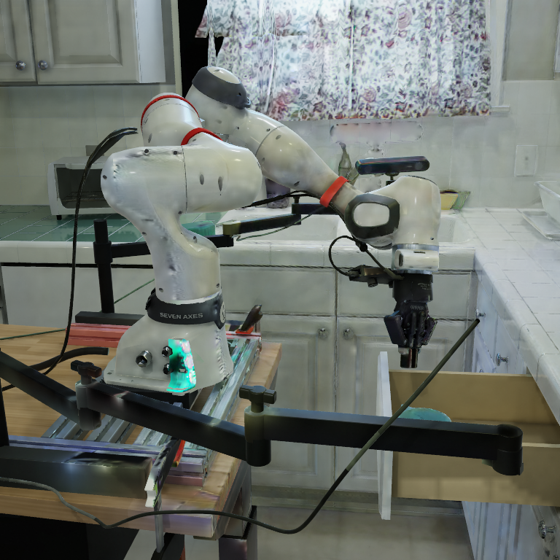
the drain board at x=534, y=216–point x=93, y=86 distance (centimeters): 168
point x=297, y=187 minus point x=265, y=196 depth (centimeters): -124
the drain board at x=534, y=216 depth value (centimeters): 238
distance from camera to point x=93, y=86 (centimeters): 260
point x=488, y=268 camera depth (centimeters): 180
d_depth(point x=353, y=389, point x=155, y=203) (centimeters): 109
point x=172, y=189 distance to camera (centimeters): 106
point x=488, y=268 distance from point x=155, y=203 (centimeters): 105
